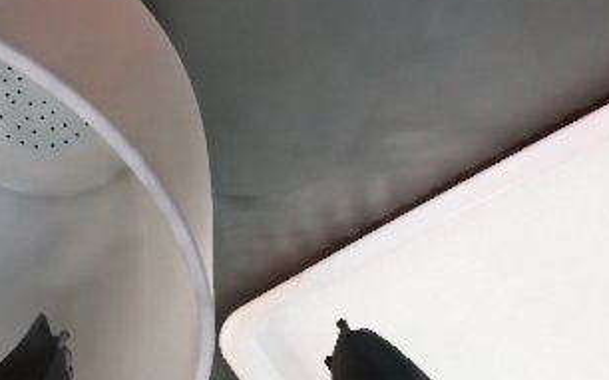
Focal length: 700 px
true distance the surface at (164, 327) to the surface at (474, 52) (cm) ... 12.0
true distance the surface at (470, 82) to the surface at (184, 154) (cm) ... 11.9
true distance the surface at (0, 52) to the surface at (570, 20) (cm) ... 16.7
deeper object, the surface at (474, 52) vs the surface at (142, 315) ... surface at (474, 52)
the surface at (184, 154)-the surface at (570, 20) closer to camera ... surface at (184, 154)
